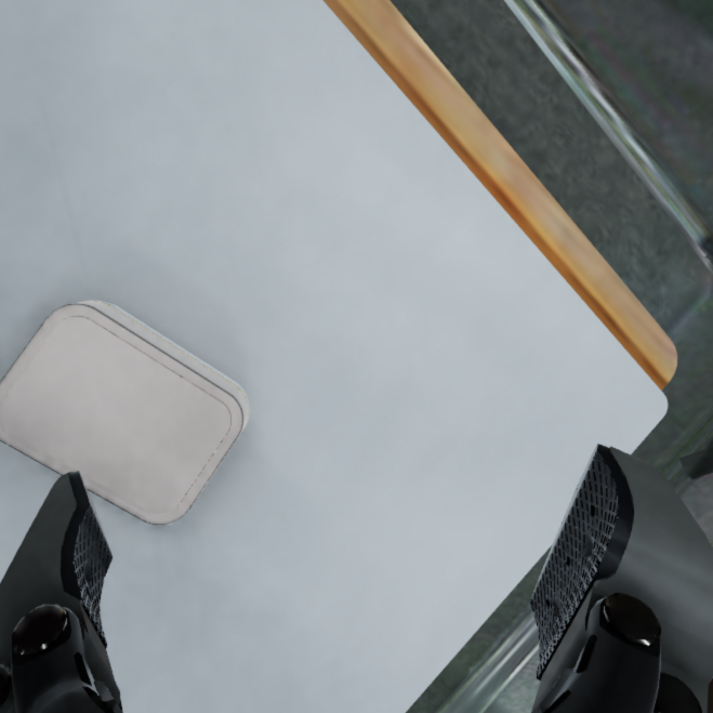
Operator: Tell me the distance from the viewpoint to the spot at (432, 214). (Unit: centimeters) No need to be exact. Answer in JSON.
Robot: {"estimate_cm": 36}
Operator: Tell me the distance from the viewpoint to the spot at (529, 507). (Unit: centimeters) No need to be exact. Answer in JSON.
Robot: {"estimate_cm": 39}
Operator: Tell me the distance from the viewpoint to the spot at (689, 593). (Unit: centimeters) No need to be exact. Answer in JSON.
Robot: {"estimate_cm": 8}
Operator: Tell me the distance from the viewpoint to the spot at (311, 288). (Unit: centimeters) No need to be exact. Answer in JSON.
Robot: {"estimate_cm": 34}
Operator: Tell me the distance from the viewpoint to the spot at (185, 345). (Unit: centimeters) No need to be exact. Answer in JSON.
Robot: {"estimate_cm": 32}
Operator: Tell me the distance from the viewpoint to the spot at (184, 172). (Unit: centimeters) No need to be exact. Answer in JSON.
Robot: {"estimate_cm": 32}
